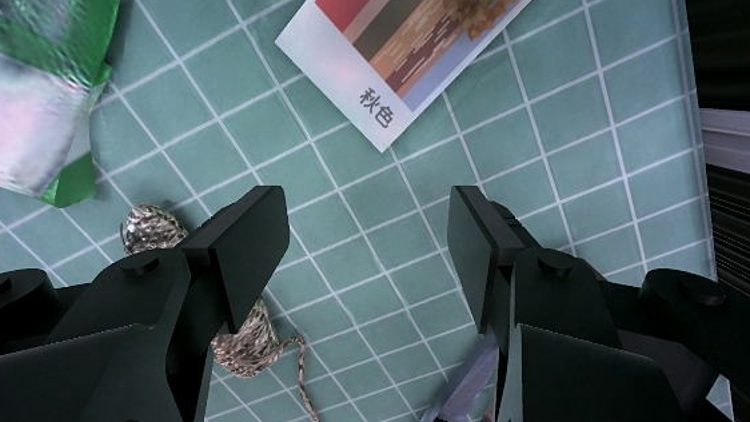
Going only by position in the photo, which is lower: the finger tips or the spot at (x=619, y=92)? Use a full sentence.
The finger tips are lower in the photo.

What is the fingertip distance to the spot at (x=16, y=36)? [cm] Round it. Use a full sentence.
Measured from the fingertips, the spot at (x=16, y=36) is 24 cm away.

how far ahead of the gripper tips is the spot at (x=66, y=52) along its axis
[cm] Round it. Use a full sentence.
Measured along the approach axis, the fingertips are short of the spot at (x=66, y=52) by 11 cm.

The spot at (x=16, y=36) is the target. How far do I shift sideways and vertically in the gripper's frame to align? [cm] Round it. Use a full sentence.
Aligning the claw with the spot at (x=16, y=36) in the end effector's frame takes 21 cm left and 6 cm up.

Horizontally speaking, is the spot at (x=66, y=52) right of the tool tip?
No

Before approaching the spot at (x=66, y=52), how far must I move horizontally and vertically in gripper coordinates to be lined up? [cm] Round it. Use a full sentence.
The in-plane displacement from the gripper axis to the spot at (x=66, y=52) amounts to 18 cm left and 5 cm up.

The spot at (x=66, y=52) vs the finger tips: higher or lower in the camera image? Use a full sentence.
The spot at (x=66, y=52) is higher in the camera image.

